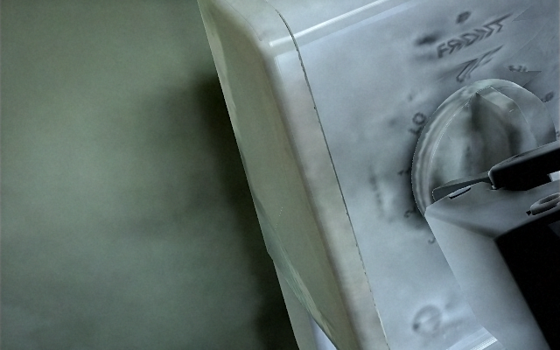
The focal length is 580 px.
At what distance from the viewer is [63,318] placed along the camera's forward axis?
350mm

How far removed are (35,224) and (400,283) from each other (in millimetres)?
203

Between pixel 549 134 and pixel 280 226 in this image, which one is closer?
pixel 549 134

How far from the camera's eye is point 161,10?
0.270 metres

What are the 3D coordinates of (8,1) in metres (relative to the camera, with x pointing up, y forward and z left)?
(0.072, 0.238, 0.112)

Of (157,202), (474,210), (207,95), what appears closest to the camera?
(474,210)

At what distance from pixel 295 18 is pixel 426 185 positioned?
6.3cm

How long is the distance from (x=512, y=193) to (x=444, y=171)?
0.086 meters

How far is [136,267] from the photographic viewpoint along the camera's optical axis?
35.4cm

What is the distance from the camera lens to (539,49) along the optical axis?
186 mm

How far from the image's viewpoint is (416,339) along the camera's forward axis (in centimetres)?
20.2

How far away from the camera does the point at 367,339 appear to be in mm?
192

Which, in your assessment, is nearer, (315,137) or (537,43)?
(315,137)

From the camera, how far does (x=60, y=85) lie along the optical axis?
26.8 cm

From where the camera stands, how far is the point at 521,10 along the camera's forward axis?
0.179 meters

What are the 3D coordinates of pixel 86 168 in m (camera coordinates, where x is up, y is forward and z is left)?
(0.003, 0.299, 0.101)

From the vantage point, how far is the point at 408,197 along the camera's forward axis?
0.183 m

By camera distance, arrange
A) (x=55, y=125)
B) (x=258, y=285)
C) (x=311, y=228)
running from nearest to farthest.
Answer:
(x=311, y=228), (x=55, y=125), (x=258, y=285)

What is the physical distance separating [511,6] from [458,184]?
0.063 m

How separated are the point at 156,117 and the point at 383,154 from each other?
0.160 meters

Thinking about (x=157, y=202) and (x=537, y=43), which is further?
(x=157, y=202)

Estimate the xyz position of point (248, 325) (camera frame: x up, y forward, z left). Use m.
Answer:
(-0.115, 0.441, 0.024)

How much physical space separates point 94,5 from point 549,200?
230 millimetres
